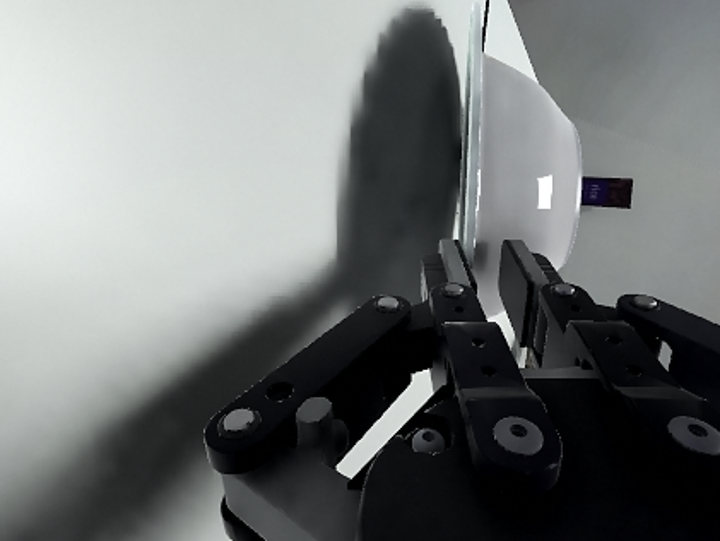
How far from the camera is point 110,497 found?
9.0 centimetres

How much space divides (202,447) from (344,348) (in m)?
0.043

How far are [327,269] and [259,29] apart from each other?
0.244 feet

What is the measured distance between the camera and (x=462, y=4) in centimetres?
24.1

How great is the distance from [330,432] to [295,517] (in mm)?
16

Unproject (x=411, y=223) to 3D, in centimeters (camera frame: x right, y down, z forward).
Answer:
(2.6, -2.4, 22.2)

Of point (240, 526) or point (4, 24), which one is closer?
point (4, 24)

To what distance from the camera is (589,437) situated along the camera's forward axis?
7.3 centimetres

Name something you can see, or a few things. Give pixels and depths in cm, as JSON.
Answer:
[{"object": "dark package", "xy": [606, 196], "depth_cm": 148.2}]

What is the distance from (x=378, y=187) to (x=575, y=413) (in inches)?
4.75

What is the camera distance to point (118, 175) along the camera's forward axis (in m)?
0.080

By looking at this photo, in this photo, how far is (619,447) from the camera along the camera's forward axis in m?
0.070

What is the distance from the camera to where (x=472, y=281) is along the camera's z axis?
0.416 ft

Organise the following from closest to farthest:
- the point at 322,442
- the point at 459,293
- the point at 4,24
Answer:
the point at 4,24 → the point at 322,442 → the point at 459,293

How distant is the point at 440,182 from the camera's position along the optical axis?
256 millimetres

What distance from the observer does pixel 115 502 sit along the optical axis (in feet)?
0.301

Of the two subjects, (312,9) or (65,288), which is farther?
(312,9)

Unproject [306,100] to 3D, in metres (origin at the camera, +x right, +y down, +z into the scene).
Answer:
(-0.014, -0.048, 0.125)
